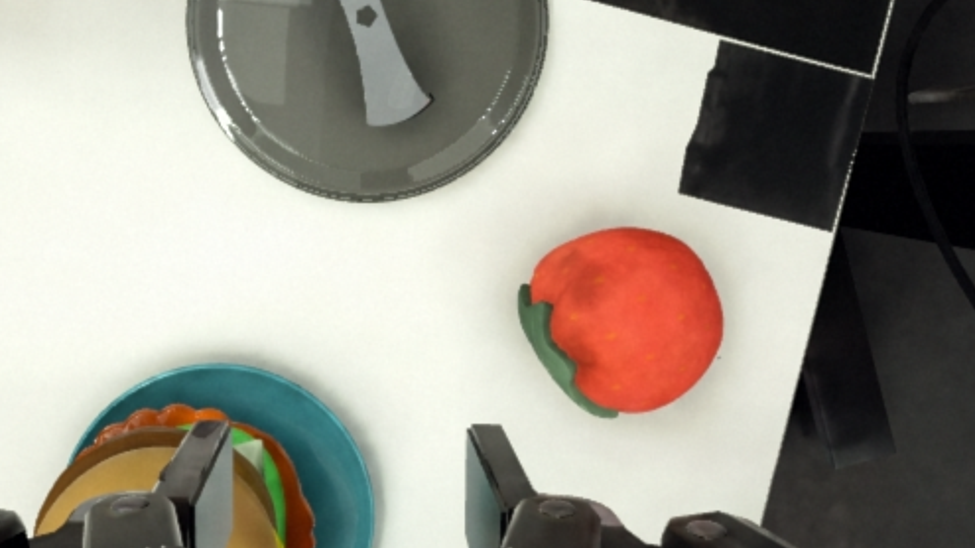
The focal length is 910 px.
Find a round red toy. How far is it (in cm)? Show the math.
Pixel: (599, 300)
Edges: (539, 362), (710, 276)
Span in pixels = √((710 − 539)² + (362 − 276)²) = 191 px
Physical span ≈ 5.3 cm
Depth = focal length × physical span / span in pixels = 910 × 5.3 / 191 = 25.3 cm
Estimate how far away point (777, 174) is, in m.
0.286
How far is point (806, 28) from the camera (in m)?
0.285
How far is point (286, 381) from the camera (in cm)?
27.6
